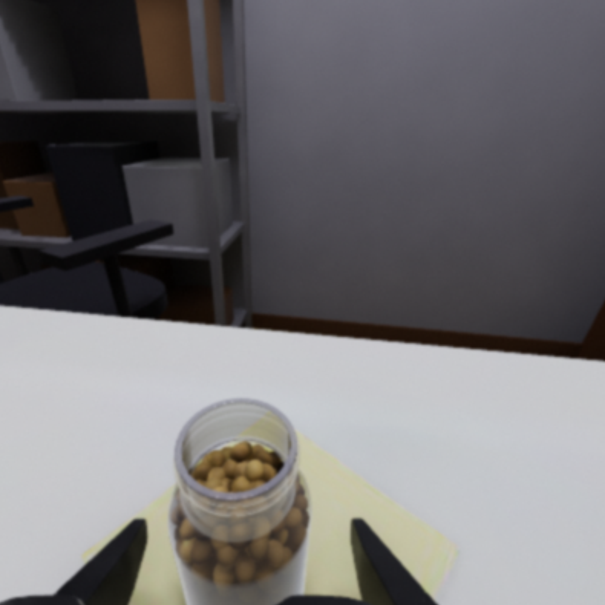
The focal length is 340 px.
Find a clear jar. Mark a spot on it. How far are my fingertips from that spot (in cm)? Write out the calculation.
Where the fingertips would meet: at (249, 529), depth ≈ 12.9 cm
Clear jar: at (239, 562), depth ≈ 9.2 cm
Ahead = object depth - fingertip depth = 9.2 - 12.9 = -3.7 cm
Right of the fingertips ≈ 0.0 cm
Down from the fingertips ≈ -1.5 cm
Straight-line distance = sqrt(ahead^2 + right^2 + down^2) = sqrt((-3.7)^2 + 0.0^2 + (-1.5)^2) = 4.0 cm
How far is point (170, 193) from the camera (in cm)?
106.4
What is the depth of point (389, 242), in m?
1.39
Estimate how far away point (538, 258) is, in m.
1.32
